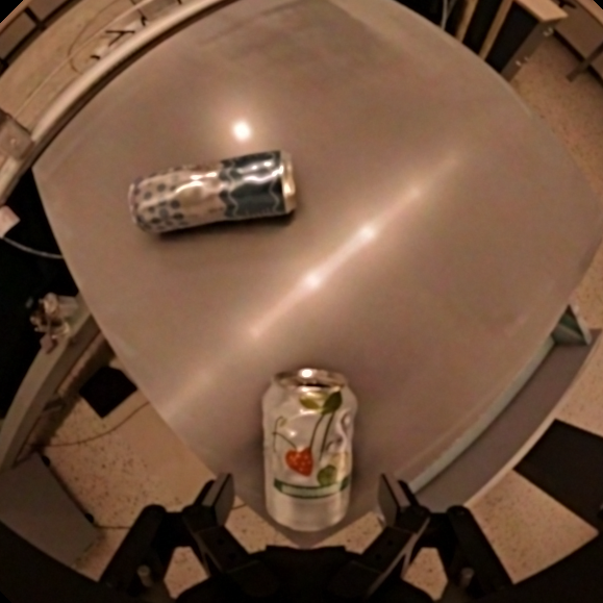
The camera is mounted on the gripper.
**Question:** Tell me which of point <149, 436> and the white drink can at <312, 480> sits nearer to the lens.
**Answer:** It looks like the white drink can at <312, 480> is nearer.

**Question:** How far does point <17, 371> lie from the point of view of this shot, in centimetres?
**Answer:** About 69.6 centimetres from the camera.

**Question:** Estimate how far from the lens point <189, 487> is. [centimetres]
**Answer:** Somewhere near 105.4 centimetres.

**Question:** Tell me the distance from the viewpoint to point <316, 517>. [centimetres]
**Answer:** Its depth is about 16.3 centimetres.

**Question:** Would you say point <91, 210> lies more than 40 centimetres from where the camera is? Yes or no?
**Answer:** no

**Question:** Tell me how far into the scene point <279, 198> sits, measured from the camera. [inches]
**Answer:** 7.9 inches, roughly.

